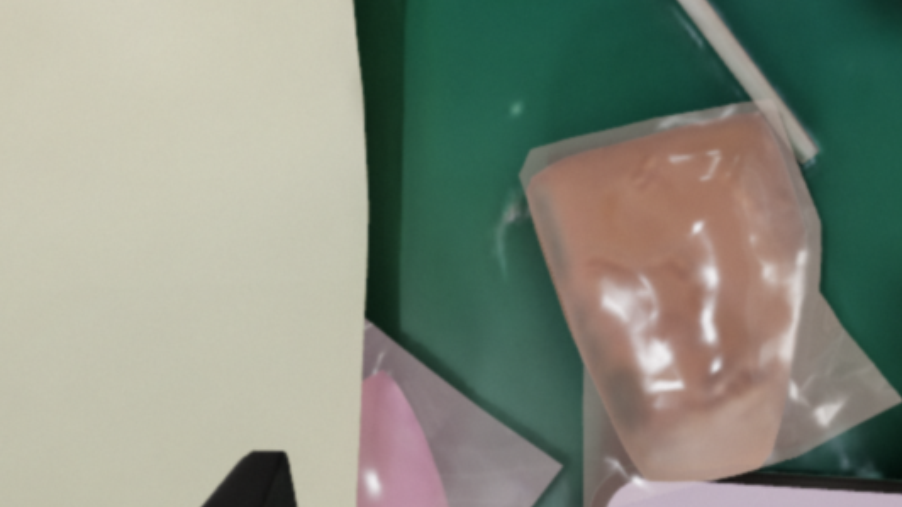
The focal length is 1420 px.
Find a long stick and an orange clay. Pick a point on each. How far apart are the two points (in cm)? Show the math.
Long stick: pixel (741, 63), depth ≈ 27.7 cm
Orange clay: pixel (745, 367), depth ≈ 25.1 cm
Offset in the image plane ≈ 5.9 cm
Depth offset = 27.7 - 25.1 = 2.6 cm
Distance = sqrt(offset in the image plane^2 + depth offset^2) = sqrt(5.9^2 + 2.6^2) = 6.4 cm
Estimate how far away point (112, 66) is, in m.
0.254
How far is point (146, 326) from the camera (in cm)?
26.3
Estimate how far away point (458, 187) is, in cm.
28.2
